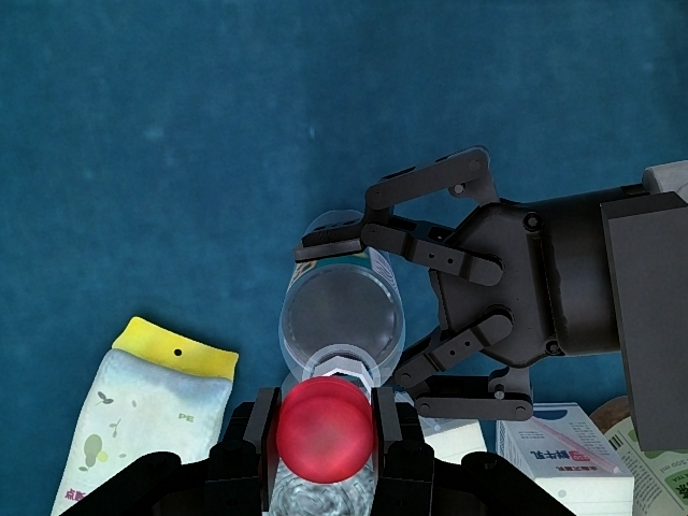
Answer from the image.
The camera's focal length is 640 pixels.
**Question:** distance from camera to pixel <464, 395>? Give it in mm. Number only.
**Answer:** 324

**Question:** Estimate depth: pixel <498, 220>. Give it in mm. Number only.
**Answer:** 291

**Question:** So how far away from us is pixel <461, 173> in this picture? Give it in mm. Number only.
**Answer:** 287

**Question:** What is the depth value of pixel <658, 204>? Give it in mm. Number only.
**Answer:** 217

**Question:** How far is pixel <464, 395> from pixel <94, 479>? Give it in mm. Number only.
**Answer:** 296

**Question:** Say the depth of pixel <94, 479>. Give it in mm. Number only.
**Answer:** 463

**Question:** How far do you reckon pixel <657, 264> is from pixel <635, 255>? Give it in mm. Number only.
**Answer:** 8

